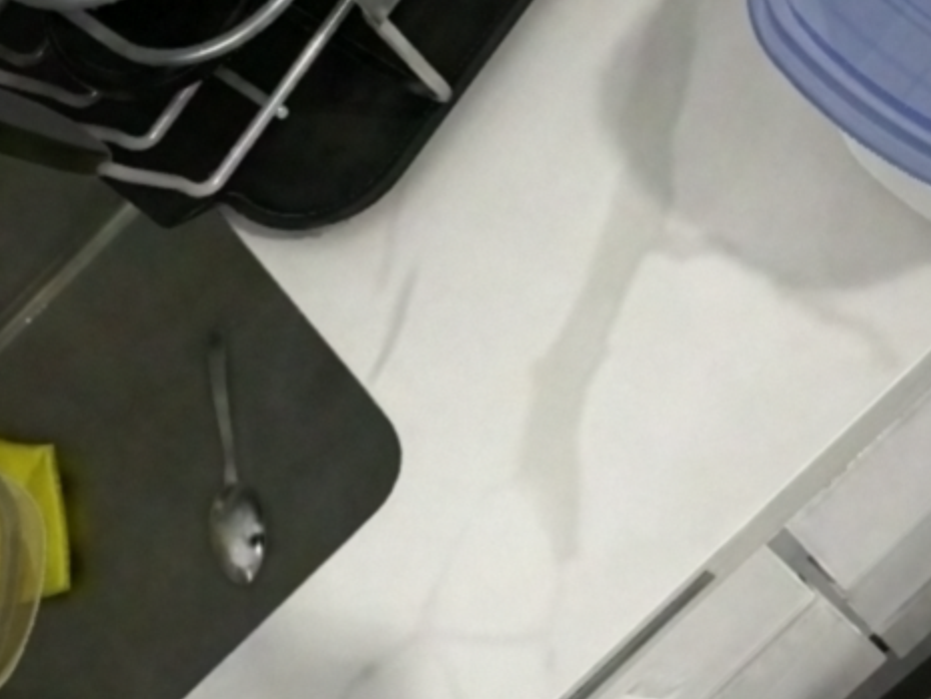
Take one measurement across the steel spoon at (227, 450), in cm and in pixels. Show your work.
Real size ≈ 15.8 cm
Edge pixels: (210, 330), (246, 583)
Size in the image = sqrt((246 - 210)^2 + (583 - 330)^2) = 256 px
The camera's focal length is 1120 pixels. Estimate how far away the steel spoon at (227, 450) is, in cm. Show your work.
Depth = focal length * real size / size in the image = 1120 * 15.8 / 256 = 69.1 cm
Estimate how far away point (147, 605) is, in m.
0.649
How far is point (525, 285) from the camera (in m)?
0.352
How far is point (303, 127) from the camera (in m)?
0.386
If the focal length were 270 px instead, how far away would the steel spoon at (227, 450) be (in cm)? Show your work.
Depth = focal length * real size / size in the image = 270 * 15.8 / 256 = 16.7 cm
